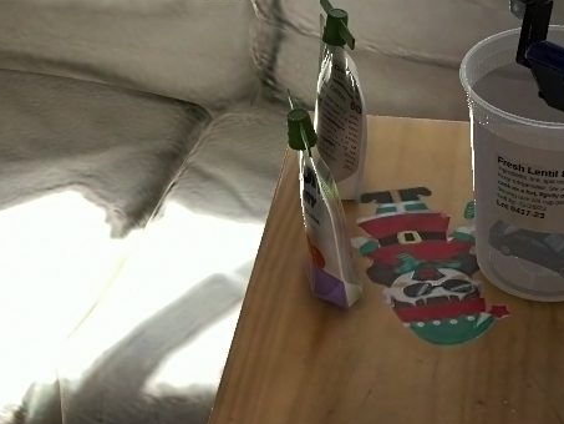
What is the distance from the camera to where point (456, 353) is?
1.011m

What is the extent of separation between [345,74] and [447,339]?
0.645 feet

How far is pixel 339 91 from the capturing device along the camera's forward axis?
1.117 m

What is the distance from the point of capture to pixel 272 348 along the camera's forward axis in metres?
1.019

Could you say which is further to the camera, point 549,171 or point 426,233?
point 426,233

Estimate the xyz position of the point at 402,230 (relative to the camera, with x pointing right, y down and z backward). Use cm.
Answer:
(7.9, 1.2, -111.5)

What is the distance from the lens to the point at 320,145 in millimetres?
1145

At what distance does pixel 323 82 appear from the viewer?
3.715 feet

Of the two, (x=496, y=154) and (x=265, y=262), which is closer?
(x=496, y=154)

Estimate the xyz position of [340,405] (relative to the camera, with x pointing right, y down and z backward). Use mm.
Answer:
(33, 111, -976)

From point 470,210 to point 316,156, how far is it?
0.165 meters

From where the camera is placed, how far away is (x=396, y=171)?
1.171 meters

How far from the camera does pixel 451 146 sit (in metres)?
1.196

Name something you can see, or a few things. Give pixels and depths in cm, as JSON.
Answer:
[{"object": "drink pouch", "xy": [318, 190], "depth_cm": 100.7}, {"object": "blue toy car", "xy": [548, 59], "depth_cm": 98.9}]

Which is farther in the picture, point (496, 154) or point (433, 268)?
point (433, 268)

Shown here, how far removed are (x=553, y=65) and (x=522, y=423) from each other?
207 millimetres

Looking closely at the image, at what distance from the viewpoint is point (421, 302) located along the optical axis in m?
1.052

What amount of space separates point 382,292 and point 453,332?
5.8 centimetres
